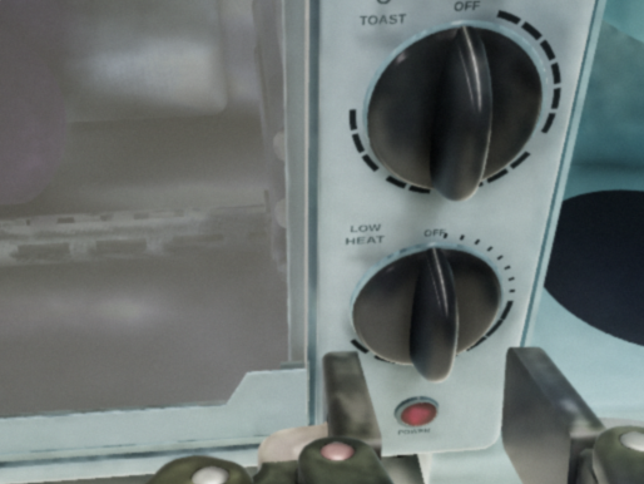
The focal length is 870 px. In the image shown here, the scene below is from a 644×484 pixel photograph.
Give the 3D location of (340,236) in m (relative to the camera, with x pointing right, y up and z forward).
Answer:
(0.004, 0.001, 0.198)

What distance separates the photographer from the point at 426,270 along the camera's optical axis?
19.9 centimetres

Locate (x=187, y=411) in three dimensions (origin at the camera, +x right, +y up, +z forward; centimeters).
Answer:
(-3.6, -4.5, 23.0)

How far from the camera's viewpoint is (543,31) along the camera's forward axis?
17.1cm

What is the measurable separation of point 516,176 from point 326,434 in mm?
82

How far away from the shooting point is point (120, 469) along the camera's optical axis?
0.791 feet

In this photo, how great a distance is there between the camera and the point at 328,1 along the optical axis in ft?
0.533

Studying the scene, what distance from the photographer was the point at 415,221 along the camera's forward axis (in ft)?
0.647

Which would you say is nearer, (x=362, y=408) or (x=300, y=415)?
(x=362, y=408)

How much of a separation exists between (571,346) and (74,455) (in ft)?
0.493

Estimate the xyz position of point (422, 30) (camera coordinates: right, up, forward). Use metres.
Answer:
(0.019, 0.041, 0.168)

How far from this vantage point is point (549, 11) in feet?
0.553

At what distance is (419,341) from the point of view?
0.675 ft

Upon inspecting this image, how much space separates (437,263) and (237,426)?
0.251 ft

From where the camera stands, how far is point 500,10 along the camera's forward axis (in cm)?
16.7

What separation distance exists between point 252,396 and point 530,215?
0.086 metres

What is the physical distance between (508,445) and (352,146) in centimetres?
6.8

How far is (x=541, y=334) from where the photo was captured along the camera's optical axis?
272 millimetres

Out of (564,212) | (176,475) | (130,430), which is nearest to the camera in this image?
(176,475)

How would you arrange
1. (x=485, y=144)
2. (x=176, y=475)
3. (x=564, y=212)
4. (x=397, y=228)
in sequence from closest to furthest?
1. (x=176, y=475)
2. (x=485, y=144)
3. (x=397, y=228)
4. (x=564, y=212)

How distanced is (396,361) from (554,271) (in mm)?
98

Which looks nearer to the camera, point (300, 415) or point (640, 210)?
point (300, 415)

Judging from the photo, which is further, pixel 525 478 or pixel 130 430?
pixel 130 430
